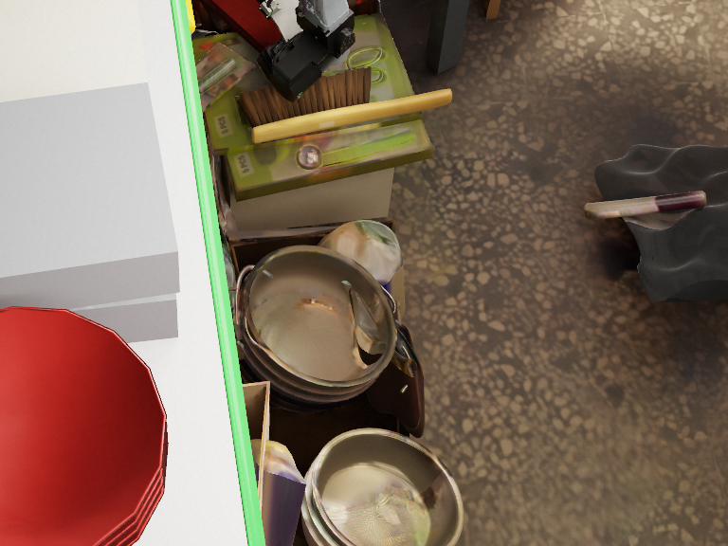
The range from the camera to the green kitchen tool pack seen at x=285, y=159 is 3.4 m.
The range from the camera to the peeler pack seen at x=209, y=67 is 3.5 m.
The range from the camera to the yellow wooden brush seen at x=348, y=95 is 3.4 m.
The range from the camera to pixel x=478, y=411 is 3.5 m.
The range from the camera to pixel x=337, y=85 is 3.4 m.
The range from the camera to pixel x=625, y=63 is 3.8 m.
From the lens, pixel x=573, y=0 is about 3.9 m away.
